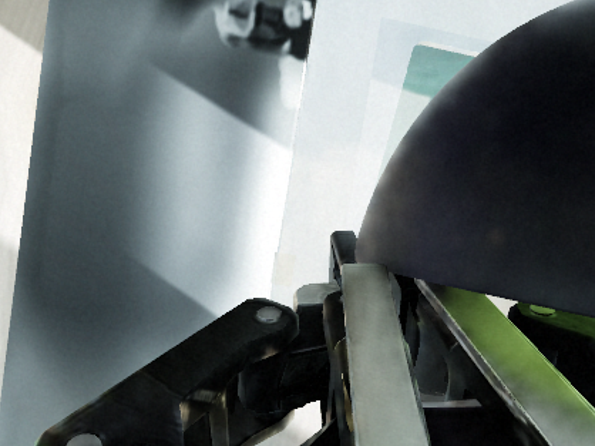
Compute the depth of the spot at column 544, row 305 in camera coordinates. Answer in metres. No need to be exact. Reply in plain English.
The spot at column 544, row 305 lies at roughly 0.09 metres from the camera.
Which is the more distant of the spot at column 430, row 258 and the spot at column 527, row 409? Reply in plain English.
For the spot at column 430, row 258 versus the spot at column 527, row 409, the deeper object is the spot at column 430, row 258.
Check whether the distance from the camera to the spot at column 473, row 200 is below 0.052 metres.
no
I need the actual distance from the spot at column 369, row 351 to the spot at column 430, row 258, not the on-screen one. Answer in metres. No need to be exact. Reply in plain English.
The spot at column 369, row 351 and the spot at column 430, row 258 are 0.03 metres apart.
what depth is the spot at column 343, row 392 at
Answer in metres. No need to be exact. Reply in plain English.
From the look of it, the spot at column 343, row 392 is 0.09 metres from the camera.
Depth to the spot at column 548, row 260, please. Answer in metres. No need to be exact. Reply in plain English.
The camera sees the spot at column 548, row 260 at a depth of 0.09 metres.
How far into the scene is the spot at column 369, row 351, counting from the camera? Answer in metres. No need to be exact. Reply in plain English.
The camera sees the spot at column 369, row 351 at a depth of 0.09 metres.
